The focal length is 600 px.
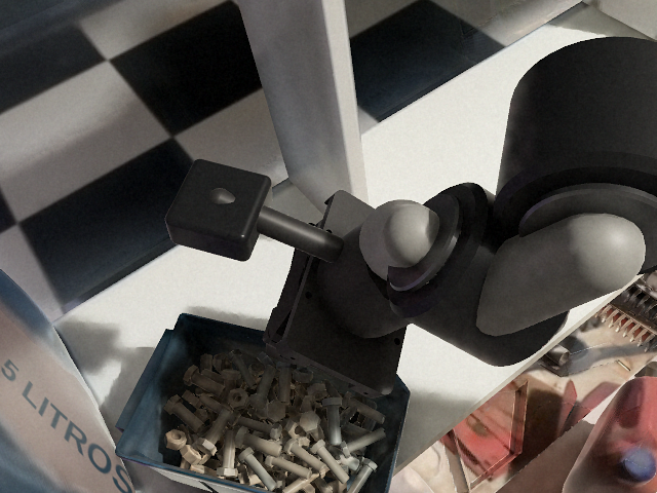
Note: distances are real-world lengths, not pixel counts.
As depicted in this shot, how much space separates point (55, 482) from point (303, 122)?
0.296m

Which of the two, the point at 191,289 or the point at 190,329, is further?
the point at 191,289

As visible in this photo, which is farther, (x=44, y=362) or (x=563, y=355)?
(x=563, y=355)

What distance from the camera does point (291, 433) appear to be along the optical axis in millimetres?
407

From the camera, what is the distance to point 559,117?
18.3 cm

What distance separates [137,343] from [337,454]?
0.676ft

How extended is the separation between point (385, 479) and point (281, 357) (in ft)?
0.356

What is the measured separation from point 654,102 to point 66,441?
0.341 metres

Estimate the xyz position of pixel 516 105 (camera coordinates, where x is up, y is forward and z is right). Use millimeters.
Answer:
(49, 209, 65)

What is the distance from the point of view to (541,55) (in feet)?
2.191

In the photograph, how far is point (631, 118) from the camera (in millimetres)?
173

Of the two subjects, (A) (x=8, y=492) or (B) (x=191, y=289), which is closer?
(A) (x=8, y=492)

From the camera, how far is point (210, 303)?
529 millimetres

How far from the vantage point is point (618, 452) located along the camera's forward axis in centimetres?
76.4

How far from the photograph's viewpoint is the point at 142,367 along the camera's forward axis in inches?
19.72

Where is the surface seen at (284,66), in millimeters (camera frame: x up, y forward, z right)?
(129, 434, -31)

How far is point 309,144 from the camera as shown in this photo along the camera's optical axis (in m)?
0.488
